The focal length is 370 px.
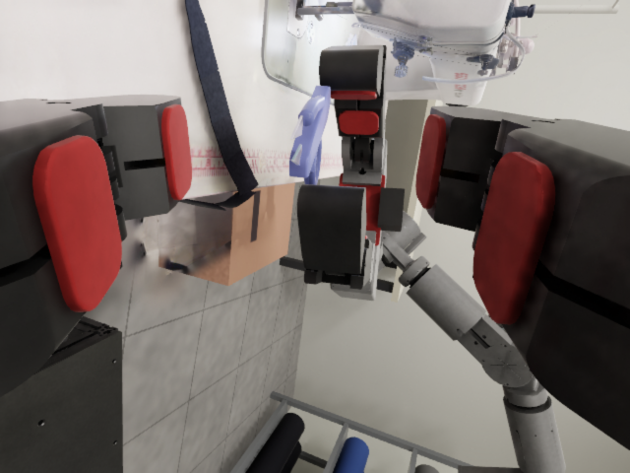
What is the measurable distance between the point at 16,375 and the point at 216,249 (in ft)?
4.11

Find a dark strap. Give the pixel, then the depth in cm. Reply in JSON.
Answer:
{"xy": [232, 144], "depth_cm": 33.4}

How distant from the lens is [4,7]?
0.545 feet

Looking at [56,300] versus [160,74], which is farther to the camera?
[160,74]

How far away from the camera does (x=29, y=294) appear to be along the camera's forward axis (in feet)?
0.20

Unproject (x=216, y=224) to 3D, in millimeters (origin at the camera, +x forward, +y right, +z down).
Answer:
(1260, -338, -42)

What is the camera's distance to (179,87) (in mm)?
275

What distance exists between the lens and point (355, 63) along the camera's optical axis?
0.23m

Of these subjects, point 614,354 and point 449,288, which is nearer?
point 614,354

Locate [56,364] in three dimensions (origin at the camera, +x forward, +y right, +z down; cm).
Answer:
(62.0, -43.5, 21.5)

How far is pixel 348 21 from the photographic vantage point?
582 millimetres

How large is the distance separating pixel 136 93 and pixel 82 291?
0.21 m

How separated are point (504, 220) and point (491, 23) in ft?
1.06

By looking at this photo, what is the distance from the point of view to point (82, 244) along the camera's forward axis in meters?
0.07

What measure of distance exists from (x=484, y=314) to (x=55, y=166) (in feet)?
2.04

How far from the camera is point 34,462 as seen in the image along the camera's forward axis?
61.9cm

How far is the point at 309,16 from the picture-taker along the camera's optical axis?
17.74 inches

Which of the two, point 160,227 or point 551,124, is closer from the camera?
point 551,124

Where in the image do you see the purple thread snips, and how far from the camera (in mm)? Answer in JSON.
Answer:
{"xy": [301, 167], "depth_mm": 179}
